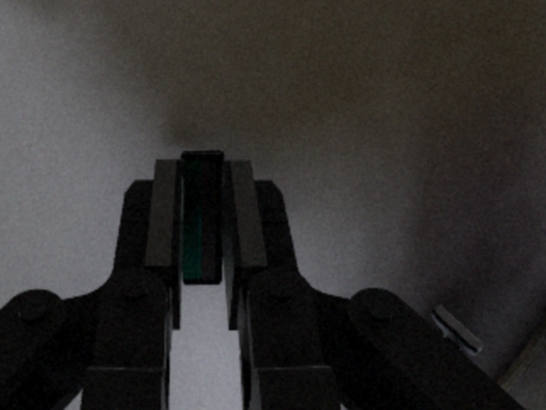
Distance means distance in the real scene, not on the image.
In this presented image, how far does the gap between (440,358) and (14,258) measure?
5.73 inches

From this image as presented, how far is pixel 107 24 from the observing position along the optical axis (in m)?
0.151

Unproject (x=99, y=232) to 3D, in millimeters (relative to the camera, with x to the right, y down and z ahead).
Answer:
(-58, 10, 176)

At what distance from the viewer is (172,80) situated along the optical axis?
0.527 feet

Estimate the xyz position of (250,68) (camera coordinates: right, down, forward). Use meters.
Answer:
(-0.007, -0.042, 0.163)

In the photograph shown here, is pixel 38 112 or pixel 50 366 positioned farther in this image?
pixel 38 112

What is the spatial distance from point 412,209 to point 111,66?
0.372 feet

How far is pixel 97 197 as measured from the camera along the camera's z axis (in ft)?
0.561

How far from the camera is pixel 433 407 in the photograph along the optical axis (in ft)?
0.284

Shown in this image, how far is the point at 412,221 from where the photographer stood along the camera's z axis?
19.2cm

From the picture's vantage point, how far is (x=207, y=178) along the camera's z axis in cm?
13.9

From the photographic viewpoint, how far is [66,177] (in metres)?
0.167

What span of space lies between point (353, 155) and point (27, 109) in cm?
10.7

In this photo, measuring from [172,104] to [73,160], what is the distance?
3.7 cm

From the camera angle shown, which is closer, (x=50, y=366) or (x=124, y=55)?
(x=50, y=366)

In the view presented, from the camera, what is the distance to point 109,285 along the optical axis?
9.8cm
